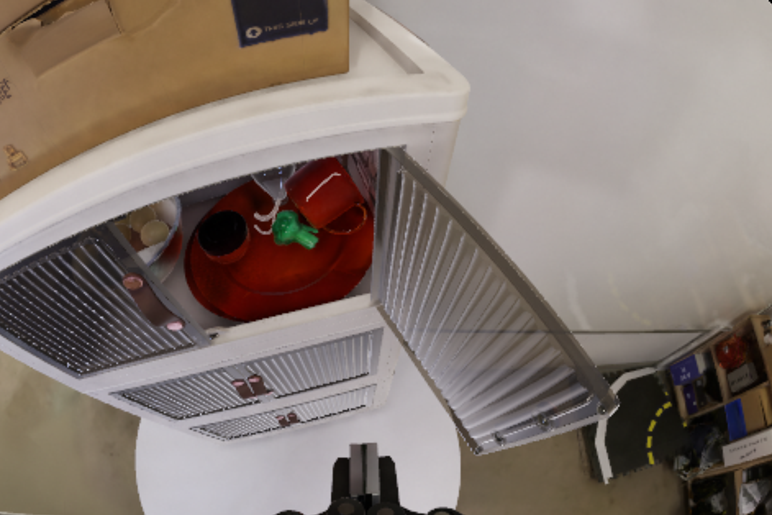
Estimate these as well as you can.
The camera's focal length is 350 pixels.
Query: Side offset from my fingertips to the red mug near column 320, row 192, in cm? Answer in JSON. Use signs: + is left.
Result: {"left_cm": 5.3}
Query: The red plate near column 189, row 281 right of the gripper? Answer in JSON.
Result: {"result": false}
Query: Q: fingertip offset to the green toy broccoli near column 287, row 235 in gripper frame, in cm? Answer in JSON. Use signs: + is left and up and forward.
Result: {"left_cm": 9.6, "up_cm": 9.6, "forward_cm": 29.4}
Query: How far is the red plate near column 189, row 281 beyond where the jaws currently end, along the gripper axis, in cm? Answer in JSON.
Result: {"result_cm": 28.4}
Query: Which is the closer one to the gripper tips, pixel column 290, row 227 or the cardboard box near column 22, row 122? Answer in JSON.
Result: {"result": "cardboard box near column 22, row 122"}
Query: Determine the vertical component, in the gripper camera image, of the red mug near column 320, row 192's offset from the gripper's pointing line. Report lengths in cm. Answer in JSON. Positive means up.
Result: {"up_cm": 14.6}
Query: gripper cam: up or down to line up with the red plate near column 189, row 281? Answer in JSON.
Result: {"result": "up"}
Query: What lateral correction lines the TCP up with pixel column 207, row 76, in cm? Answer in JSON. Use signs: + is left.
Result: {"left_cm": 9.4}
